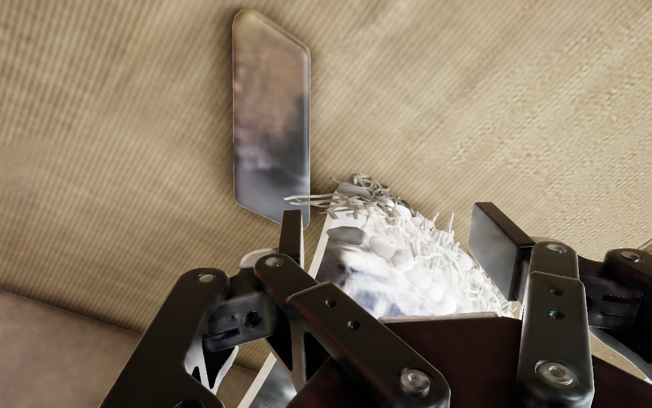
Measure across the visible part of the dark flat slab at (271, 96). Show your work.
Real size ≈ 12.3 cm
Edges: (271, 19), (271, 219)
Size in pixels = 219 - 19 = 200 px
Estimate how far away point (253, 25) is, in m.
0.21
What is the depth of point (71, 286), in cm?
33.2
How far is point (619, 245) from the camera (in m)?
0.33
